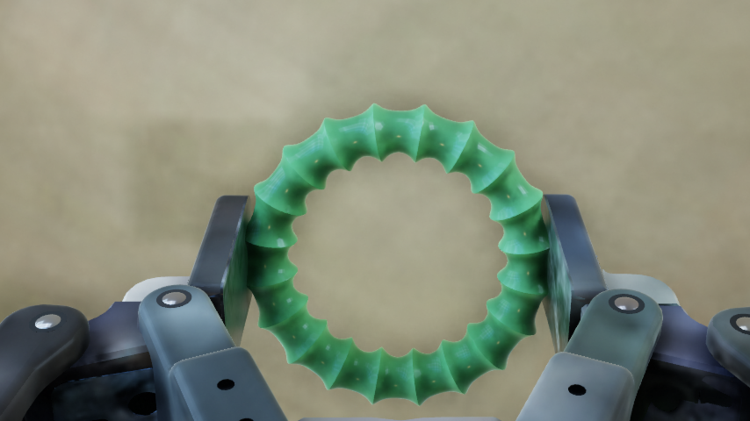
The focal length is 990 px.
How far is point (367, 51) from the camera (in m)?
0.229
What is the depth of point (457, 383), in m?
0.202
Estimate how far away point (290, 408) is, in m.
0.252
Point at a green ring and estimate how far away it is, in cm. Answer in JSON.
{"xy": [474, 353], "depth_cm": 20.2}
